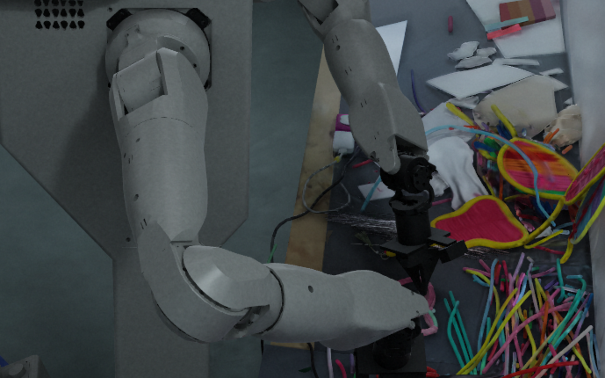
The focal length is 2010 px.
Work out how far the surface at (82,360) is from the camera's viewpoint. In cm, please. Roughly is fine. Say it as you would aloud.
four hundred fifty-three centimetres
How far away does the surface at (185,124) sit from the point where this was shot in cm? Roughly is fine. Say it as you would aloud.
two hundred seventy-six centimetres
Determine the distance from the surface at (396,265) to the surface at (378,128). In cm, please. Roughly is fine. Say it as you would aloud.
thirty-four centimetres
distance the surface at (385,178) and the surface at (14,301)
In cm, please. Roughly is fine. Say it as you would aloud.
one hundred sixty-four centimetres
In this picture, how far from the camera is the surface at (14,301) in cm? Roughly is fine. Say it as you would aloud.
four hundred seventy-one centimetres
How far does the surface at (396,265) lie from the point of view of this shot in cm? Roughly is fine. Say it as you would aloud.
three hundred fifty-seven centimetres
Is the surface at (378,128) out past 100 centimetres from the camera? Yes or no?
yes
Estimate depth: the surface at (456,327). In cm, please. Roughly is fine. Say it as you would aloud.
three hundred forty-one centimetres
